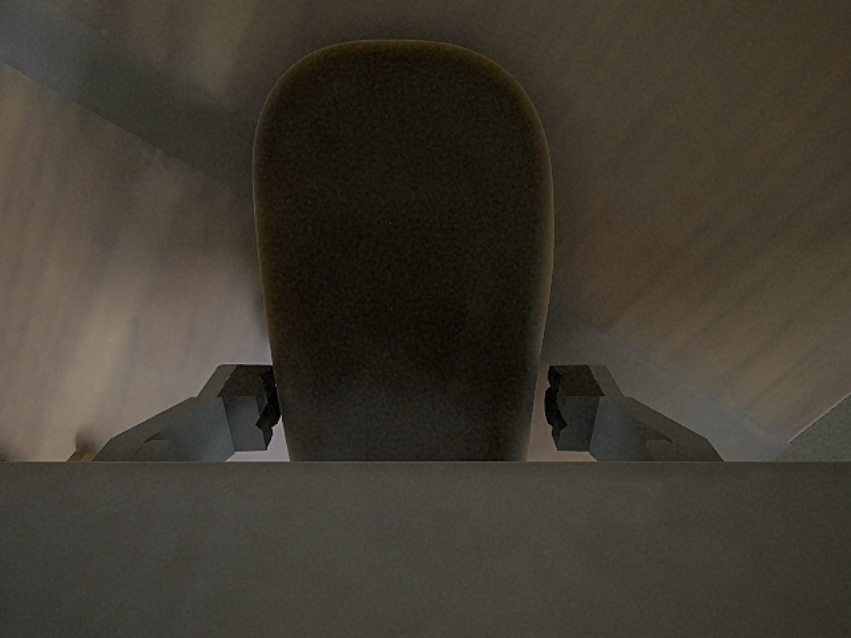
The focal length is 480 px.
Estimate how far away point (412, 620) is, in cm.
6.2
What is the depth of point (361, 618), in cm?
6.2
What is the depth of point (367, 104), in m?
0.091
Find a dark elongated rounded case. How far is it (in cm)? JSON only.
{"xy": [387, 205], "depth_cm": 9.6}
